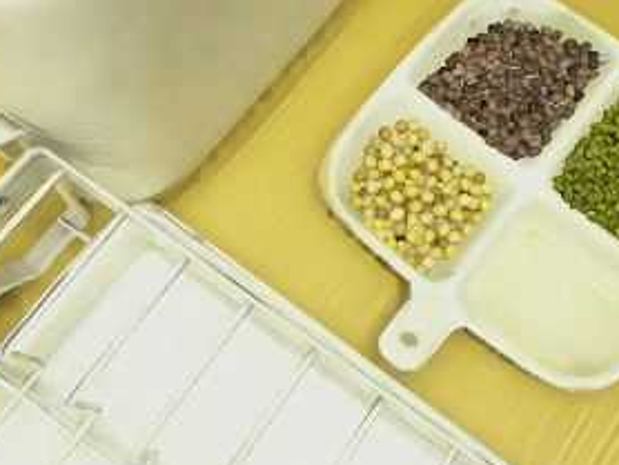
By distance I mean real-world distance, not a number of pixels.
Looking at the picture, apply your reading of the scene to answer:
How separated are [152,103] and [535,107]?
188 mm

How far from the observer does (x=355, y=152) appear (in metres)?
0.34

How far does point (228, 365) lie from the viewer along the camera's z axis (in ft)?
1.01

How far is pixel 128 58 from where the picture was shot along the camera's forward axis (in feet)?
0.74

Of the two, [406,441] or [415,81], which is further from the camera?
[415,81]

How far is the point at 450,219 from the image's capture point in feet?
1.08

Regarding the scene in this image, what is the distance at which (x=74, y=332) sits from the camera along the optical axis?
0.31 meters

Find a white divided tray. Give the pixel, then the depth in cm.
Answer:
(526, 243), 33.4 cm

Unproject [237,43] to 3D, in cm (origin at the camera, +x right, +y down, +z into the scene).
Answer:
(-2.9, -7.5, 28.4)

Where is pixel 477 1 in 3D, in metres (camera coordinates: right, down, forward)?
(0.084, -0.116, 0.356)

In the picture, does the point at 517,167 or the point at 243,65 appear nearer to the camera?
the point at 243,65

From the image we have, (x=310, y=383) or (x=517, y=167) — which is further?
(x=517, y=167)

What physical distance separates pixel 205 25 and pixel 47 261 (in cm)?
13.8

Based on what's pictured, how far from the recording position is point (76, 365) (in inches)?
12.00

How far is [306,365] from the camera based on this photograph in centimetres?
23.4

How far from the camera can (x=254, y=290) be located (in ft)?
1.00

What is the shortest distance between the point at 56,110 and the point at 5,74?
2.2 cm

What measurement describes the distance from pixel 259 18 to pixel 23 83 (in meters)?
0.10
